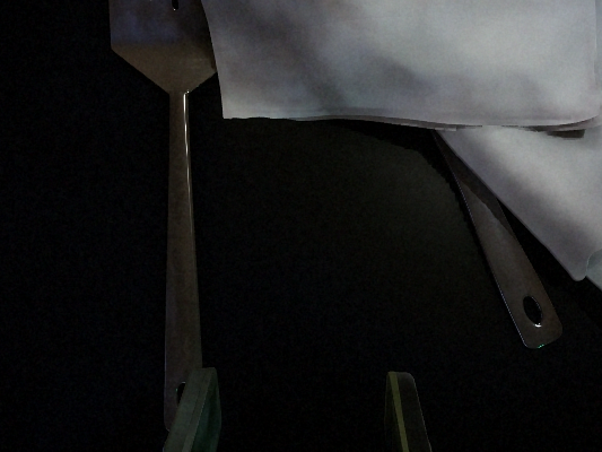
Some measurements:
The camera depth at the slotted metal utensil seen at (163, 41) is 0.223 metres.
Judging by eye, the spot at (288, 51) is 0.199 metres from the camera.
Relative to the camera, the spot at (528, 442) sits at a depth of 0.213 metres.
Measured from the camera, the spot at (551, 194) is 0.192 metres away.
The estimated distance from the slotted metal utensil seen at (163, 41) to the spot at (156, 351) is 0.144 metres.
The image puts the spot at (156, 351) at a depth of 0.224 metres.
The spot at (371, 181) appears at a camera distance of 0.219 metres.
